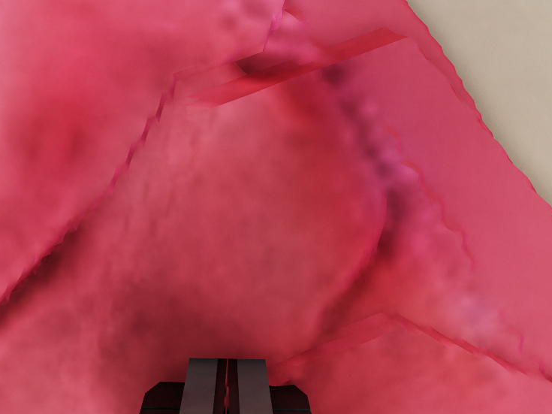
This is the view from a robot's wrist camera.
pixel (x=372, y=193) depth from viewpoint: 6.0 inches
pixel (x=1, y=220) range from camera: 6.0 inches
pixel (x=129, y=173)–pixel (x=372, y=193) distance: 1.7 inches
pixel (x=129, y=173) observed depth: 5.9 inches
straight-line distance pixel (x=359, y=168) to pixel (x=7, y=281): 2.6 inches
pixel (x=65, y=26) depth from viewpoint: 5.8 inches
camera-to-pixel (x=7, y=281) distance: 6.0 inches
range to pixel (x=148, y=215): 5.9 inches
